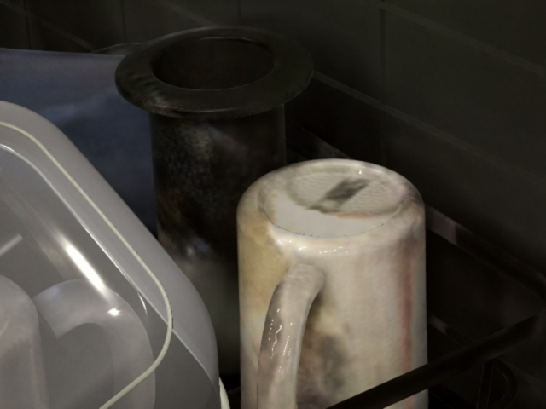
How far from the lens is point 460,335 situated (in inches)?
27.93

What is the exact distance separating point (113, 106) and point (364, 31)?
0.116 metres

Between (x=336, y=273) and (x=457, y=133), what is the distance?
10.0cm

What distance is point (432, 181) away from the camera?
74.6cm

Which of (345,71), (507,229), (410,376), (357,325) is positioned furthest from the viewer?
(345,71)

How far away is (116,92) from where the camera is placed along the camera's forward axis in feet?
2.550

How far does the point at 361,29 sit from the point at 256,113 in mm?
78

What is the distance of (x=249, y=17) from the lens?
2.655 ft

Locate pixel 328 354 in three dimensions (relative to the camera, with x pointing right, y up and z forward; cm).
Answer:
(2.1, -5.7, 67.3)

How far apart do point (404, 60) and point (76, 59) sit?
153 mm

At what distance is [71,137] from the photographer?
2.503 ft

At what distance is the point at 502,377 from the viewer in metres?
0.755

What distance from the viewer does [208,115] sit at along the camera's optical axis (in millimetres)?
676

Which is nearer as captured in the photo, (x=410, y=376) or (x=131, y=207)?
(x=410, y=376)

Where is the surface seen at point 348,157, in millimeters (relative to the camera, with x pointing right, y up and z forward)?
(32, 20, 753)

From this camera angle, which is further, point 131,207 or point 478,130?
point 131,207

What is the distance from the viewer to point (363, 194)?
688mm
